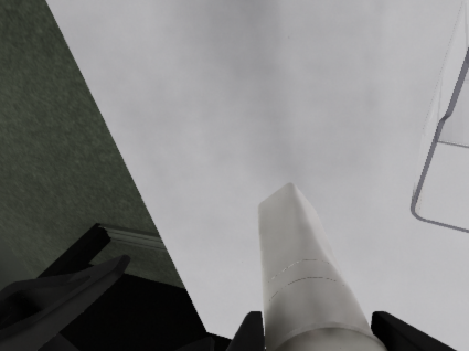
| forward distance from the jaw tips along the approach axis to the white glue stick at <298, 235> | 27 millimeters |
